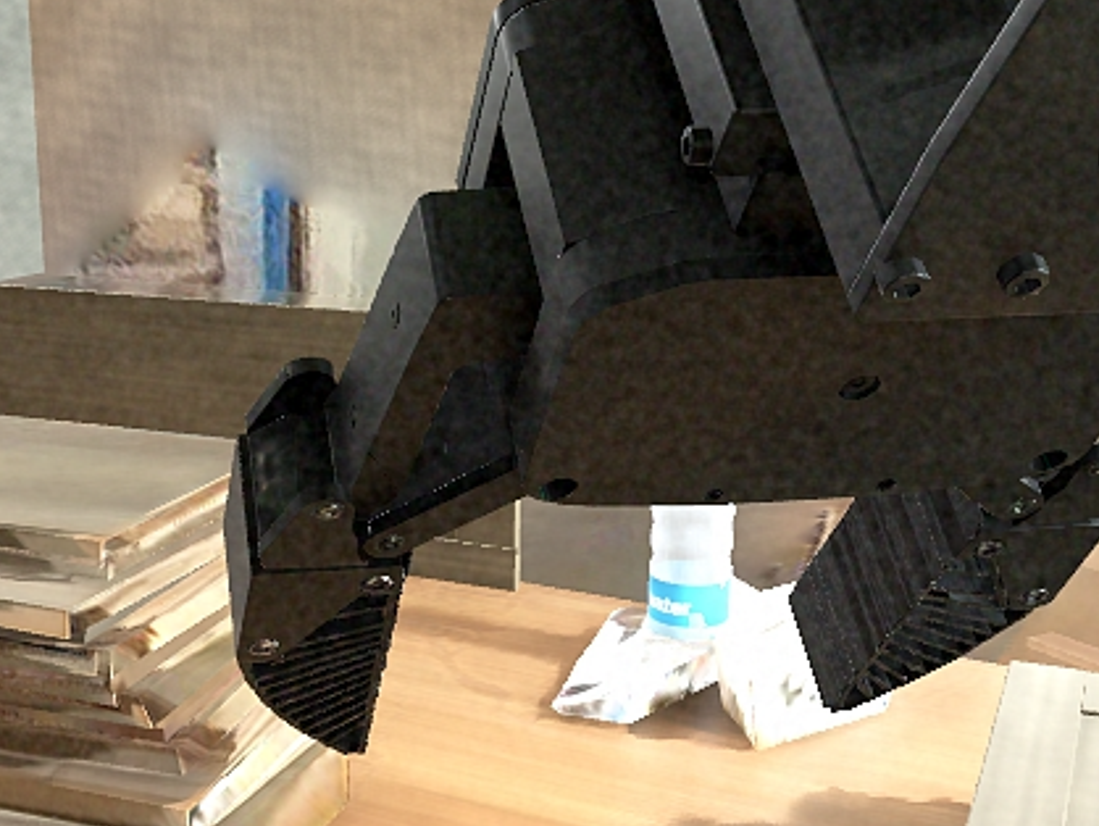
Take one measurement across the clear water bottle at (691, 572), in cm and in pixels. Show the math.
True span ≈ 6.3 cm
Edges: (649, 571), (730, 574)
Apparent span = √((730 - 649)² + (574 - 571)²) = 81 px
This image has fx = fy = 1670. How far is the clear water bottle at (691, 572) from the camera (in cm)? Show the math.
Depth = focal length × true span / apparent span = 1670 × 6.3 / 81 = 129.9 cm
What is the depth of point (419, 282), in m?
0.22
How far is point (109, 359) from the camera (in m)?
1.74
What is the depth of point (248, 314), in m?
1.65
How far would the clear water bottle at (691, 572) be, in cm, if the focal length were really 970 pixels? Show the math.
Depth = focal length × true span / apparent span = 970 × 6.3 / 81 = 75.4 cm
